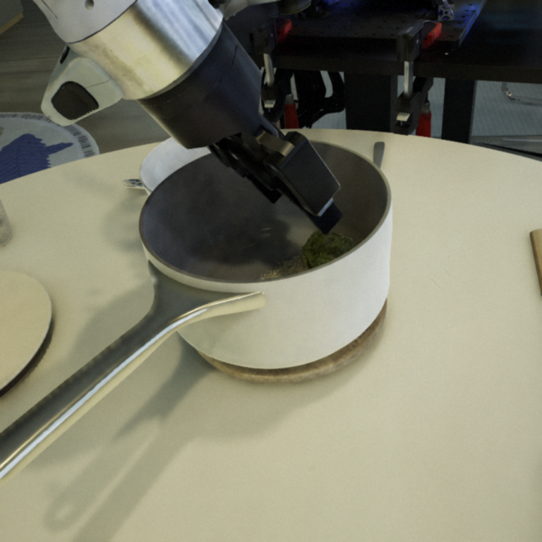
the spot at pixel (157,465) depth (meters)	0.427
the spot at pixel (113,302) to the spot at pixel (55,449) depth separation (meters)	0.126
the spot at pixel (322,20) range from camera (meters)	0.856
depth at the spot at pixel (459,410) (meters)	0.431
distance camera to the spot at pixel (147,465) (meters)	0.428
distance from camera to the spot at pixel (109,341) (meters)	0.533
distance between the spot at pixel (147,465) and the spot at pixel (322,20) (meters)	0.688
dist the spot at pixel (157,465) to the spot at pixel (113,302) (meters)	0.199
